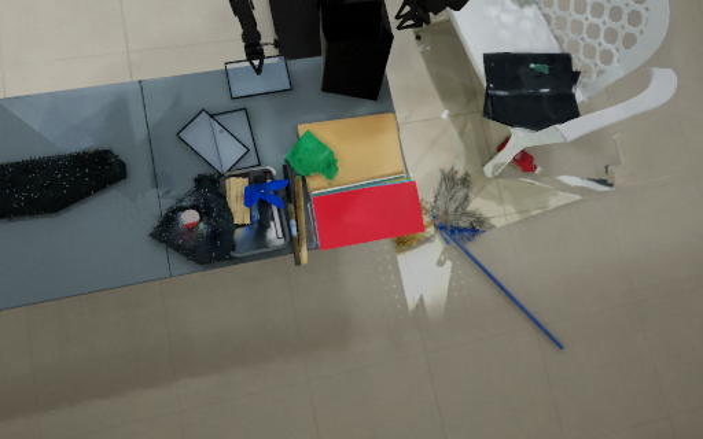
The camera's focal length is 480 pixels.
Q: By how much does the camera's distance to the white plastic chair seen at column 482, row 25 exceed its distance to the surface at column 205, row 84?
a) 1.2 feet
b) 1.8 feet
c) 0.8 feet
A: b) 1.8 feet
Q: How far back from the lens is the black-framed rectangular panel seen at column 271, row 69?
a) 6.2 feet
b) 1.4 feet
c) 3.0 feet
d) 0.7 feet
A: a) 6.2 feet
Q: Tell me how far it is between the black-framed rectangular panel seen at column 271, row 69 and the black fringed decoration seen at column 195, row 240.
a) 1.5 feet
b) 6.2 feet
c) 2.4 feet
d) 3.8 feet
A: c) 2.4 feet
